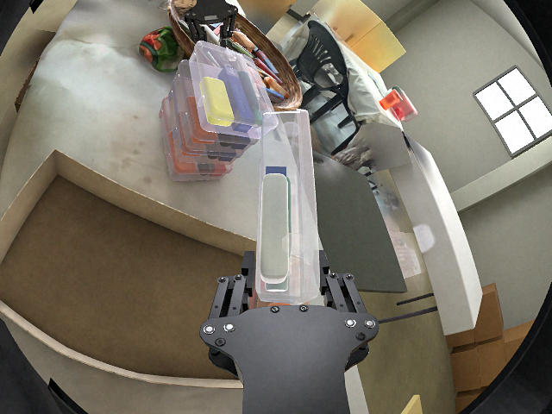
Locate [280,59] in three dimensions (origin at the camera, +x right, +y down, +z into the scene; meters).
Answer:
(0.015, -0.464, 0.720)

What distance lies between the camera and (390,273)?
2.728ft

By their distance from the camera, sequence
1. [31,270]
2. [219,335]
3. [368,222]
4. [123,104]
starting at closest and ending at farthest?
[219,335]
[31,270]
[123,104]
[368,222]

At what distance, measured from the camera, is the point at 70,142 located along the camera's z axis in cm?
29.1

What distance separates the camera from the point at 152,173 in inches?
14.52

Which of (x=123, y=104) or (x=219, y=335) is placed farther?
(x=123, y=104)

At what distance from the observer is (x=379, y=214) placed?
956 millimetres

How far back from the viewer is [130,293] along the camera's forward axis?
0.907 feet

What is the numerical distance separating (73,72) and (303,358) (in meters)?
0.548

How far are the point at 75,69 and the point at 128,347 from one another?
0.478 meters

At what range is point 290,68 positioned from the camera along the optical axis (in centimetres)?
70.8

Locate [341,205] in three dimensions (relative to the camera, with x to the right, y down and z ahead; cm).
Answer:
(20.6, -0.4, 79.6)

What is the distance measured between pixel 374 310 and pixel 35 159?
6.600 feet

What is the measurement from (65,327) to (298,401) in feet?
0.946

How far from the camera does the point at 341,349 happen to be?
0.102m

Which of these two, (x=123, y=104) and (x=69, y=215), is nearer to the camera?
(x=69, y=215)

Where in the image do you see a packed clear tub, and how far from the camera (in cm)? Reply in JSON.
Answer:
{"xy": [289, 221], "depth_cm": 16.9}

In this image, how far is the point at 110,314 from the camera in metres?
0.248
